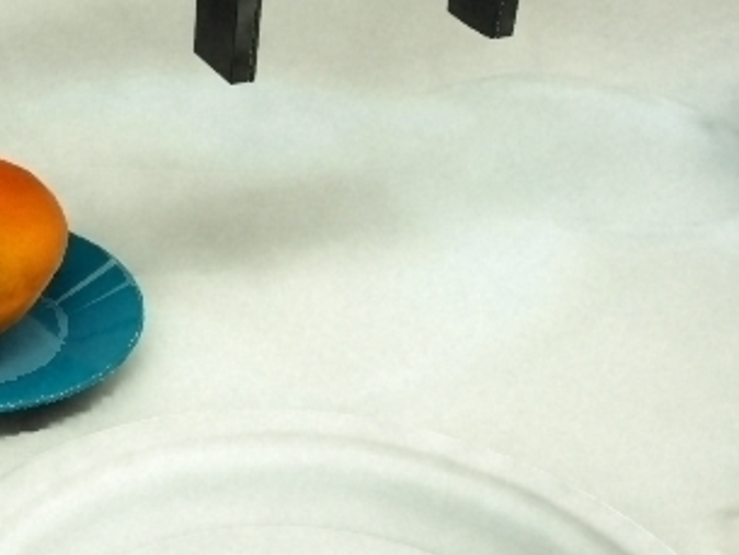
The spot at <333, 39> and the spot at <437, 490>: which one is nearer to the camera?
=> spot at <437, 490>
i need the depth for the spot at <61, 461>
Use cm. Just the number.
=> 46
Of the two, the spot at <502, 546> and the spot at <514, 236>, which is closest to the camera?
=> spot at <502, 546>
